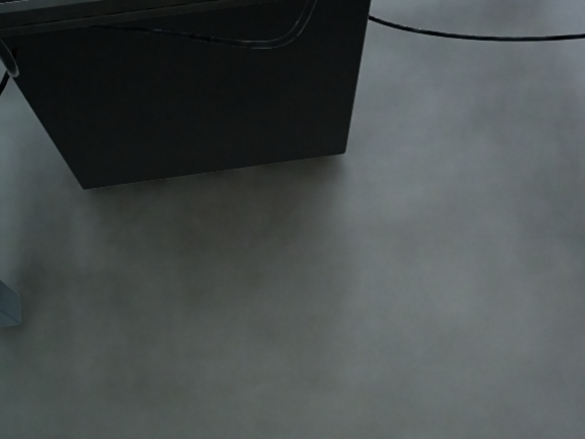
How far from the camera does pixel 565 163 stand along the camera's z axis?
126.0 cm

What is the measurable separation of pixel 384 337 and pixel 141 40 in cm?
59.1

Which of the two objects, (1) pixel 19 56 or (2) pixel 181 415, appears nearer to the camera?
(1) pixel 19 56

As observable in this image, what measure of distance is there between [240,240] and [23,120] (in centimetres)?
46.2

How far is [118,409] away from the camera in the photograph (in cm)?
109.4

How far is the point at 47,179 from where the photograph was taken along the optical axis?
4.070ft

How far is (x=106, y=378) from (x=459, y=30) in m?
0.896

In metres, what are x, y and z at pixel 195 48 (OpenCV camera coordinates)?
(-0.123, -0.217, 0.900)

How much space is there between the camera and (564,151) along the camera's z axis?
1269mm

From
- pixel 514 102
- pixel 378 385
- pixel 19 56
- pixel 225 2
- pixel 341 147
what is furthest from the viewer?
pixel 514 102

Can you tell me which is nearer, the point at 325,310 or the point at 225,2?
the point at 225,2

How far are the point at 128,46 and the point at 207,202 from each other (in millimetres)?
401

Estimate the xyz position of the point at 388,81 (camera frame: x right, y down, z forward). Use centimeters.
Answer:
(17.7, -25.4, 132.1)

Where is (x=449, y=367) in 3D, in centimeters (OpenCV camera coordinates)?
(24.5, 23.1, 112.4)

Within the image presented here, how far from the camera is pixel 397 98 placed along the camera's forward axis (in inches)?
51.49

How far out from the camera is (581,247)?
120.2 centimetres

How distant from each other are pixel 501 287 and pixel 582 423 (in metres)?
0.236

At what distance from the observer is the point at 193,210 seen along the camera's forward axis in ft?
4.004

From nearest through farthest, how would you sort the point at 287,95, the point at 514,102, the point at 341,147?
the point at 287,95
the point at 341,147
the point at 514,102

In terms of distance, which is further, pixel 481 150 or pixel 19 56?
pixel 481 150

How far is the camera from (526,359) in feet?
3.708

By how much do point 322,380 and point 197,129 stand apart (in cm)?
43.4

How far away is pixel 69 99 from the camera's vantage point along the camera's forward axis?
0.958m
